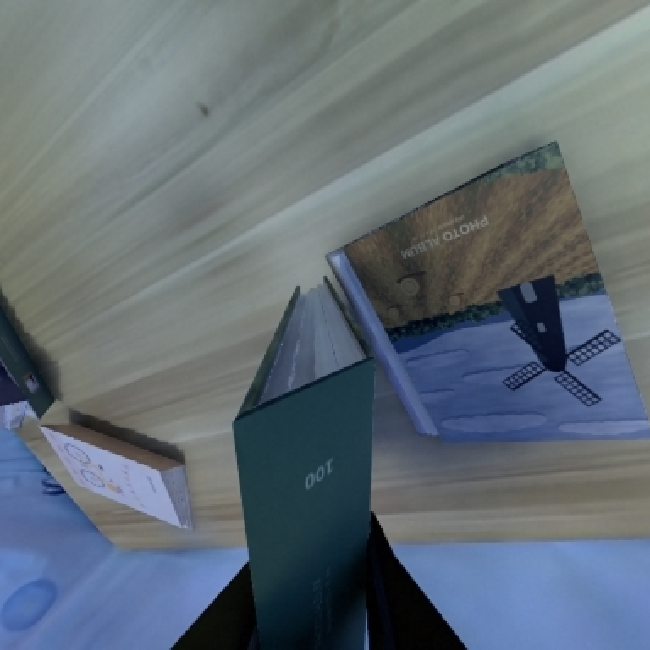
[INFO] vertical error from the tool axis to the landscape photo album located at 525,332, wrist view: 8.8 cm up.
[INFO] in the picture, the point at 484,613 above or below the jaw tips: Below.
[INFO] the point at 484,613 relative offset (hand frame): 12.2 cm right / 14.3 cm down / 11.2 cm forward.
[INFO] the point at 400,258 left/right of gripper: Right.
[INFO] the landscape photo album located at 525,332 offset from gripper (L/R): 11.6 cm right.
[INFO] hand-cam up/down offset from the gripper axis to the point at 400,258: 13.3 cm up.
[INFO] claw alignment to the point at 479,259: 8.6 cm right / 13.0 cm up.
